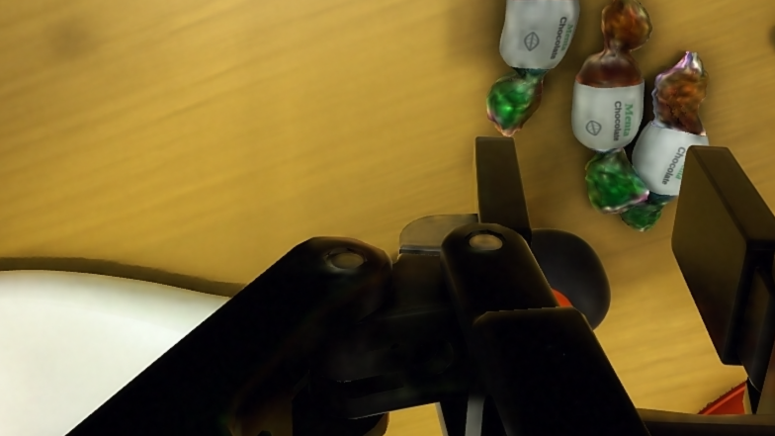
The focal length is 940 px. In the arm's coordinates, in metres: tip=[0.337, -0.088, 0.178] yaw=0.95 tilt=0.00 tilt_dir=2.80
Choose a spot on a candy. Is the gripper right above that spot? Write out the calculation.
Candy: at (544, 1)
Where the gripper would land: (540, 29)
Gap right in the picture ≈ 0.000 m
Gap up in the picture ≈ 0.007 m
Picture right, in the arm's axes = (cos(yaw), sin(yaw)) = (cos(0.95), sin(0.95)) = (0.582, 0.813)
Picture up, in the arm's axes = (-sin(yaw), cos(yaw)) = (-0.813, 0.582)
Move = gap right × picture right + gap up × picture up = 0.000 × (0.582, 0.813) + 0.007 × (-0.813, 0.582) = (-0.006, 0.004) m
Target = tip + move = (0.337, -0.088) + (-0.006, 0.004) = (0.331, -0.084) m
Distance to move = √((-0.006)² + 0.004²) = 0.007 m
Lined up (within 0.02 m)? 0.007 < 0.02, so yes
